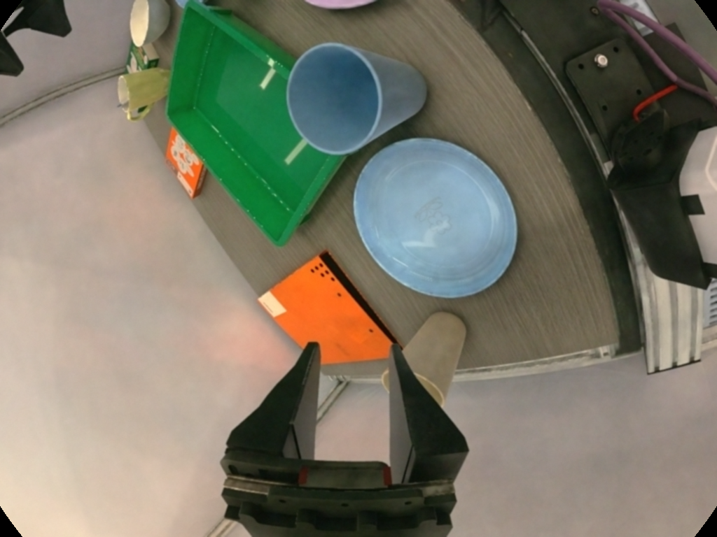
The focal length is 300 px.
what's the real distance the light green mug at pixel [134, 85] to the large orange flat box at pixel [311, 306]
roughly 58.5 centimetres
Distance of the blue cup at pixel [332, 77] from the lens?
roughly 22.7 centimetres
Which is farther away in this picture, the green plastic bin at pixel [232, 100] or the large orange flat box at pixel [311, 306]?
the large orange flat box
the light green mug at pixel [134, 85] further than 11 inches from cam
yes
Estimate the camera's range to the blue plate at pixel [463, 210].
roughly 31.5 centimetres
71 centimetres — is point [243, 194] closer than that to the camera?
yes
